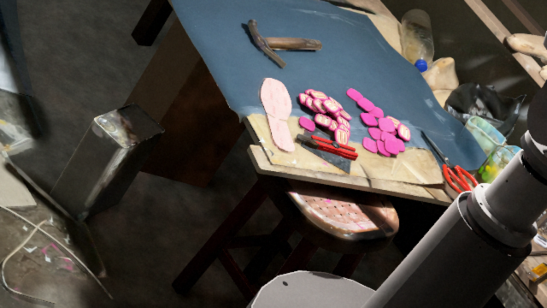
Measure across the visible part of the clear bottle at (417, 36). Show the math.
True size ≈ 7.6 cm
Endpoints: (403, 38), (432, 35)
Size in pixels = √((432 − 403)² + (38 − 35)²) = 29 px
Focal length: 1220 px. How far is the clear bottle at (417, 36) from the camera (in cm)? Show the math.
Distance from the camera = focal length × true size / size in pixels = 1220 × 7.6 / 29 = 319.7 cm
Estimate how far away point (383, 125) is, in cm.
279.7
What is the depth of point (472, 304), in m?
2.182
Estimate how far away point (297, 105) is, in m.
2.704
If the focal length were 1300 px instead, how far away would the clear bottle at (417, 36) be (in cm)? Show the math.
Distance from the camera = focal length × true size / size in pixels = 1300 × 7.6 / 29 = 340.7 cm
